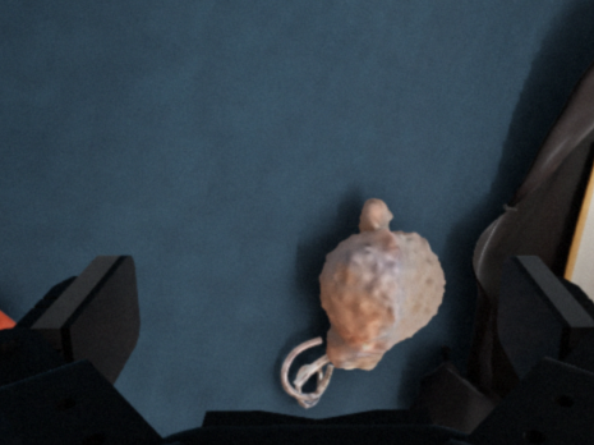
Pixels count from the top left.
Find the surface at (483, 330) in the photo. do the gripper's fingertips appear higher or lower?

Higher

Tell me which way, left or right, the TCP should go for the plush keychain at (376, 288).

Right

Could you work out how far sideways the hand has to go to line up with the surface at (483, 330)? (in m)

Right: 0.093 m

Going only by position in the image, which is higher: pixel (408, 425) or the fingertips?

The fingertips

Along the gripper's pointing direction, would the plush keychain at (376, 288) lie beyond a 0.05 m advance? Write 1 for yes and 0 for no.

1

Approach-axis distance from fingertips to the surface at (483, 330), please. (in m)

0.186 m

